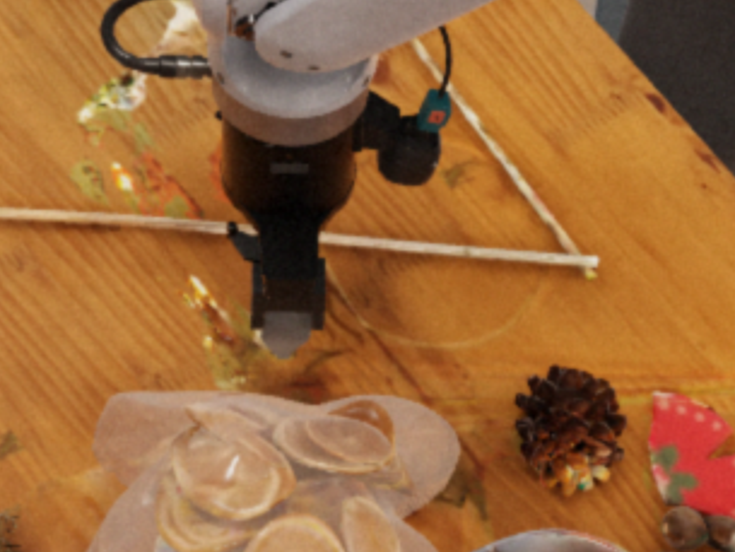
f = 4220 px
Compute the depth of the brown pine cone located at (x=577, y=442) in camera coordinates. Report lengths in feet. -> About 7.1 feet.
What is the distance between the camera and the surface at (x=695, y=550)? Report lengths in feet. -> About 7.1 feet.
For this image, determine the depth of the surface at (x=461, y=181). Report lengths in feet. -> About 7.5 feet.
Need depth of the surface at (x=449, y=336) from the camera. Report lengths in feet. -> About 7.3 feet.
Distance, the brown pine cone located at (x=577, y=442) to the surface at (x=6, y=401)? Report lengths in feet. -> About 1.0 feet.
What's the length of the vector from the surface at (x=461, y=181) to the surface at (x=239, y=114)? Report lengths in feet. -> About 0.9 feet.
